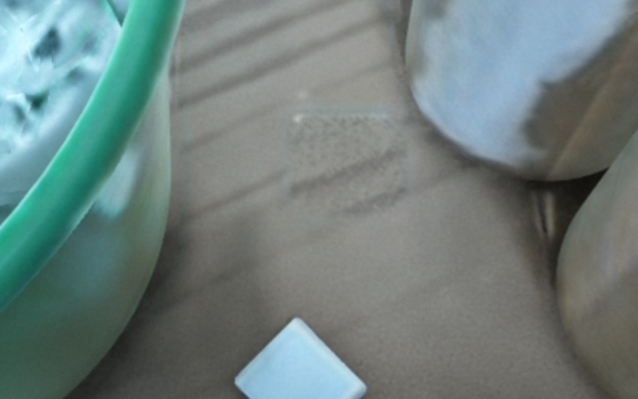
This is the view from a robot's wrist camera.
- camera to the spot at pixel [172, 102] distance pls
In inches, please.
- About 9.3 inches
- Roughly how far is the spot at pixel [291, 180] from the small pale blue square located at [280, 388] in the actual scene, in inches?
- About 1.9 inches
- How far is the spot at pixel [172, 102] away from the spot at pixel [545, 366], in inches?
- About 4.0 inches
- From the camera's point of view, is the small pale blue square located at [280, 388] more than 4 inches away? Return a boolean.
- True
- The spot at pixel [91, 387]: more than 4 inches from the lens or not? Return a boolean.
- True
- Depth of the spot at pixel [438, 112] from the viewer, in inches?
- About 8.8 inches
